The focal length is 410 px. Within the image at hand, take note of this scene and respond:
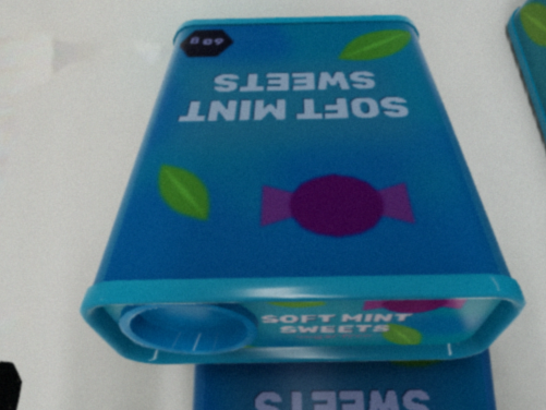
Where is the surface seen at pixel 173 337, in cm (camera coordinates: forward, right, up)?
(9.9, -2.3, -3.0)

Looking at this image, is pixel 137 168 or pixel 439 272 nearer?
pixel 439 272

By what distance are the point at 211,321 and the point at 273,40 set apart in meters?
0.085

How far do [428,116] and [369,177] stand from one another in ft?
0.088

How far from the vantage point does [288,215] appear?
0.085m

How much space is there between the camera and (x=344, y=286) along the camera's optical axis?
7.4 centimetres

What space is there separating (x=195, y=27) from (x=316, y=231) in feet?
0.292

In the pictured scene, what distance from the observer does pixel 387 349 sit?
9.9 centimetres

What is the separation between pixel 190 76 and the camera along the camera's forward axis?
0.117m

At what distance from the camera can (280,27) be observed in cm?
13.1

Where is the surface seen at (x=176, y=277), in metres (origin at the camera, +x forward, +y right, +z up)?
(0.078, -0.018, -0.013)

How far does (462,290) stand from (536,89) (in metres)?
0.121

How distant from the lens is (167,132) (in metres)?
0.103

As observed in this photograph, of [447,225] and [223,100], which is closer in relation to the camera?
[447,225]

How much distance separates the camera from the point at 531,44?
0.491ft

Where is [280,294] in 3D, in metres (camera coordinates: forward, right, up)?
(0.074, 0.001, -0.016)

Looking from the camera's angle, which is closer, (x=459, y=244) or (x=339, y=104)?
(x=459, y=244)

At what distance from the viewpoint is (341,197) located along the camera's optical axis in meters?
0.087

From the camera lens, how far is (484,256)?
3.02 inches

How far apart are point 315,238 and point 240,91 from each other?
51mm
